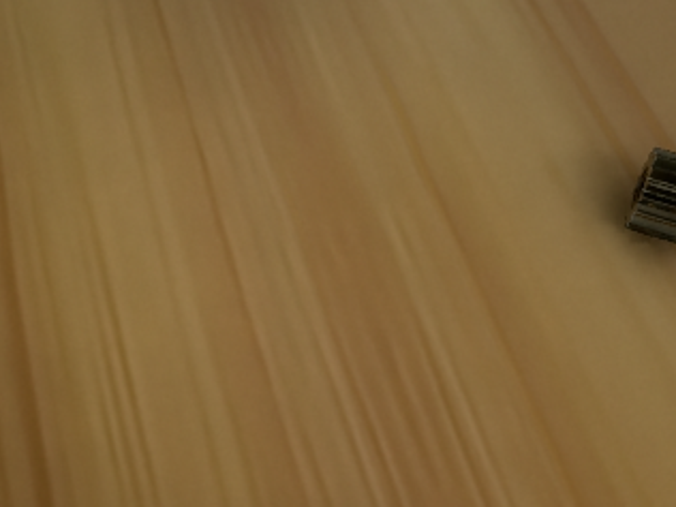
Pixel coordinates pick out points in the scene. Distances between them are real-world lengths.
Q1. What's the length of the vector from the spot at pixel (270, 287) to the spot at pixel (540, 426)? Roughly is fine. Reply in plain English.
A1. Measured point to point, the spot at pixel (270, 287) and the spot at pixel (540, 426) are 0.06 m apart.

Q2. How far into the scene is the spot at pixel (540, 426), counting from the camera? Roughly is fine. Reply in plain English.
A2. From the lens, the spot at pixel (540, 426) is about 0.20 m away.

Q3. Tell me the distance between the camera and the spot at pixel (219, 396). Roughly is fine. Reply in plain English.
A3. The spot at pixel (219, 396) appears at a camera distance of 0.20 m.

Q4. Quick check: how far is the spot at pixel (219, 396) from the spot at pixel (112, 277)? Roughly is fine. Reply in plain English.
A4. Straight-line distance, the spot at pixel (219, 396) to the spot at pixel (112, 277): 0.04 m.

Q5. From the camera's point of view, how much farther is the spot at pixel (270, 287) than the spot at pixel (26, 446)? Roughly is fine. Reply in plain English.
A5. Compared with the spot at pixel (26, 446), the spot at pixel (270, 287) is farther from the lens by 0.03 m.

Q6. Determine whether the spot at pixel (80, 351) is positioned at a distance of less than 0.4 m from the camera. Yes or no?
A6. yes

